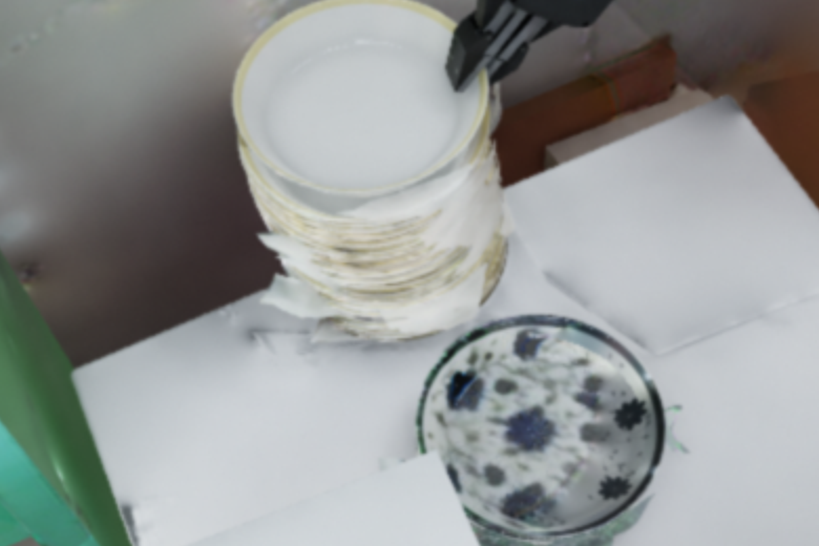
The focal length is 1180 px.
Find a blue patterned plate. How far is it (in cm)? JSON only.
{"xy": [549, 402], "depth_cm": 92.6}
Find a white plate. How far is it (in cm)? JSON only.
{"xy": [374, 74], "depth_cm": 91.2}
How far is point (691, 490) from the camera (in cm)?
93.0
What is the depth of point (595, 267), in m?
1.038
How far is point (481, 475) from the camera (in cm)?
90.3
